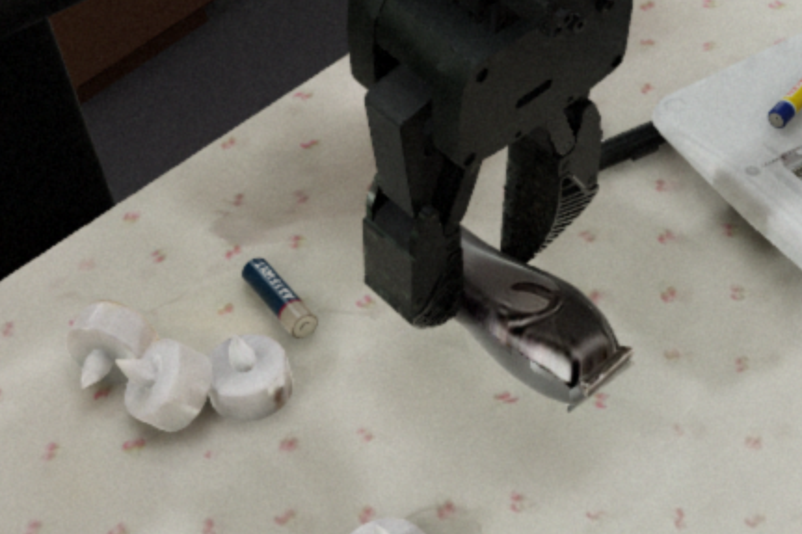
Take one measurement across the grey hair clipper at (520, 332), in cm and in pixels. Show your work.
True size ≈ 4.2 cm
Edges: (498, 366), (558, 277)
Size in pixels = √((558 − 498)² + (366 − 277)²) = 107 px
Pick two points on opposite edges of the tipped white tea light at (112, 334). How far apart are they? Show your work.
True size ≈ 3.8 cm
Edges: (82, 379), (132, 307)
Size in pixels = √((132 − 82)² + (379 − 307)²) = 88 px
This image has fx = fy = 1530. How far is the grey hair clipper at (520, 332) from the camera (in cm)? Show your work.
Depth = focal length × true size / size in pixels = 1530 × 4.2 / 107 = 60.1 cm
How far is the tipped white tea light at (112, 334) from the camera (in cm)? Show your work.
Depth = focal length × true size / size in pixels = 1530 × 3.8 / 88 = 66.1 cm
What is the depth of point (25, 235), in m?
1.15
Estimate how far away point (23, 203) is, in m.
1.13
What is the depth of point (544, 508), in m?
0.62
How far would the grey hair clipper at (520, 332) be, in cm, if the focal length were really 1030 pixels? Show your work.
Depth = focal length × true size / size in pixels = 1030 × 4.2 / 107 = 40.4 cm
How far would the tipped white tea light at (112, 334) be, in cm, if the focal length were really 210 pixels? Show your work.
Depth = focal length × true size / size in pixels = 210 × 3.8 / 88 = 9.1 cm
